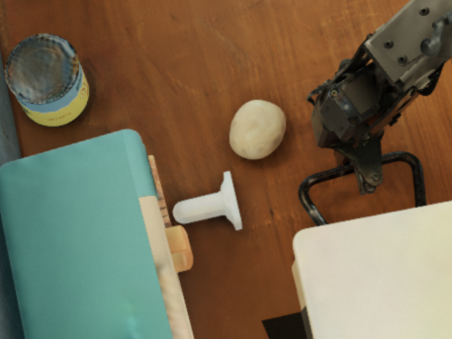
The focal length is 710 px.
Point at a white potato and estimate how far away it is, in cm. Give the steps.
Location: (260, 122)
Edges: (250, 158), (264, 100)
Apparent span = √((264 - 250)² + (158 - 100)²) = 60 px
Actual span ≈ 5.2 cm
Distance from the camera = focal length · actual span / apparent span = 710 · 5.2 / 60 = 61.5 cm
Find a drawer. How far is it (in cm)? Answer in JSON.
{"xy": [316, 215], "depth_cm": 56.6}
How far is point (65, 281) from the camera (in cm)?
46.7
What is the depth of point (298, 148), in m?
0.624
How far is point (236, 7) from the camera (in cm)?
65.7
